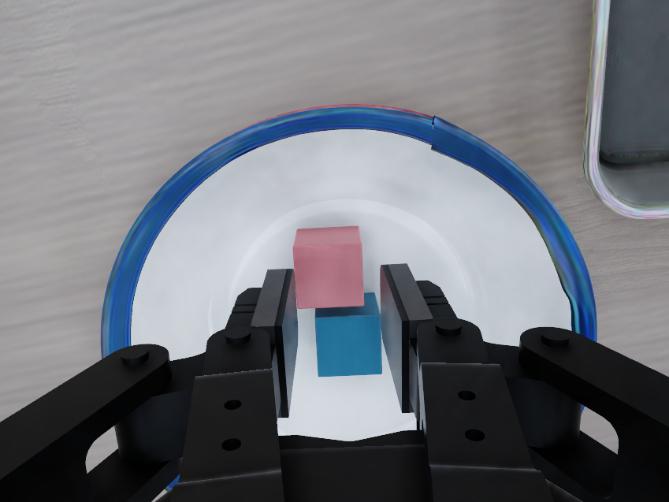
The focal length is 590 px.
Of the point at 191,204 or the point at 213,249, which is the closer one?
the point at 191,204

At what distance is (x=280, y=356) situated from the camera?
12.2 cm

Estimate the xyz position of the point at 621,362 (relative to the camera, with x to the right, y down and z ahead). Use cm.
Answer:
(4.8, 1.9, 10.0)

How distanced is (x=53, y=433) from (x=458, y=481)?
0.195 feet

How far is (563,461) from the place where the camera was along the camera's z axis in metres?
0.106

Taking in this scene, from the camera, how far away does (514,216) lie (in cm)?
16.8

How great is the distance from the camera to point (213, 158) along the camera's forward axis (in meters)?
0.154

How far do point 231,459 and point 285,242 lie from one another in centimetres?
12.4

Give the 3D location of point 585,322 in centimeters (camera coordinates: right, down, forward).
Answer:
(7.2, 2.1, 17.0)

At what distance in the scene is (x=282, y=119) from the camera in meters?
0.151

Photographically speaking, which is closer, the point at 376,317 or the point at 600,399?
the point at 600,399

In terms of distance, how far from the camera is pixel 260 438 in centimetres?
7.5

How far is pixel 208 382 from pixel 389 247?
0.372 feet

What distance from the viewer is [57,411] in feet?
0.300

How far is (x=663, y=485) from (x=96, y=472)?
0.308ft

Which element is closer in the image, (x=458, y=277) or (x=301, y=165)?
(x=301, y=165)

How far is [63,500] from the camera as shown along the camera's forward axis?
8.7 centimetres
